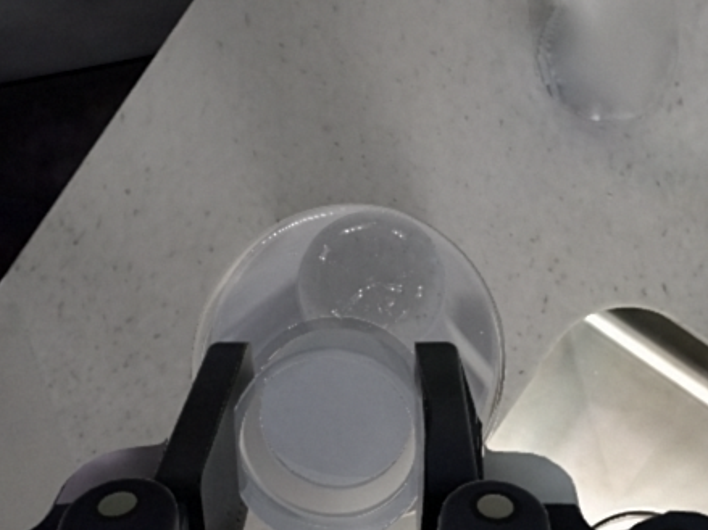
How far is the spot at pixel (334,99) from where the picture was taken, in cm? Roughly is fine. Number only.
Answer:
40
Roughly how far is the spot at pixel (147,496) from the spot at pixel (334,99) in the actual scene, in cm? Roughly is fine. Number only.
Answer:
33
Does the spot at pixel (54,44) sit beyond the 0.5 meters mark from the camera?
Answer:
Yes.
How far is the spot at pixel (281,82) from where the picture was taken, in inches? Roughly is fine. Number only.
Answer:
16
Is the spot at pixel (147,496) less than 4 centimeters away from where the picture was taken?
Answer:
No.
